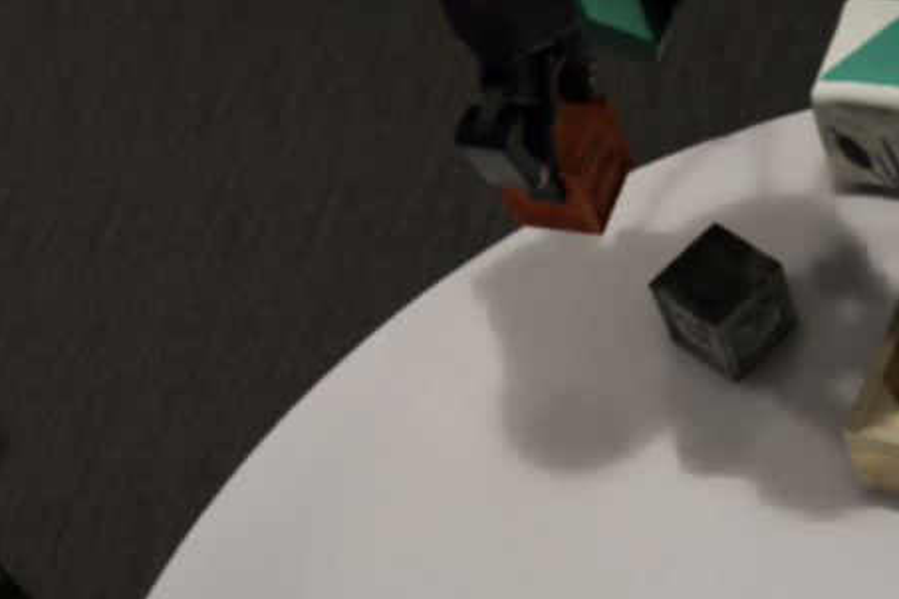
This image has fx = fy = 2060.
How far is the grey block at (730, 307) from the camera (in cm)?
118.6
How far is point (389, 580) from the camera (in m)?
1.162
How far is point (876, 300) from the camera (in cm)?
116.7
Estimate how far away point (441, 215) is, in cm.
232.1
